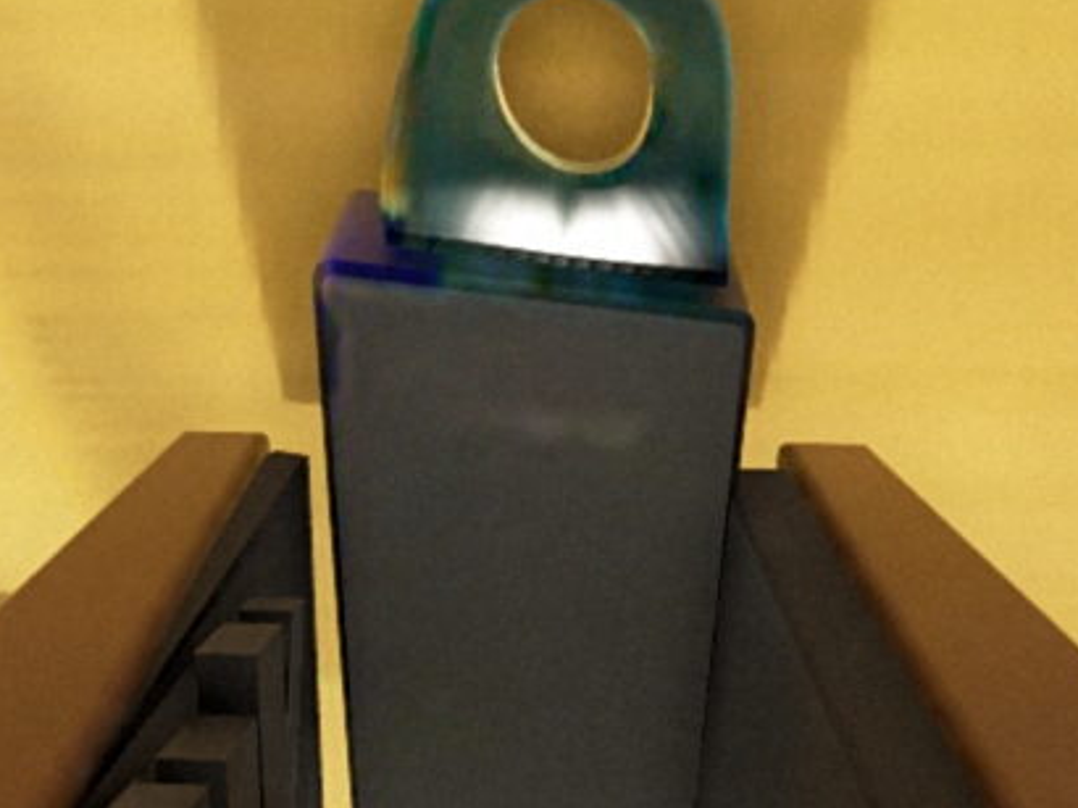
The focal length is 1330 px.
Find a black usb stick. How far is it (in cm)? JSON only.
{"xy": [464, 372], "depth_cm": 5.6}
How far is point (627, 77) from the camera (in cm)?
8.3
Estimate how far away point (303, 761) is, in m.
0.06
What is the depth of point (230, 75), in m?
0.08
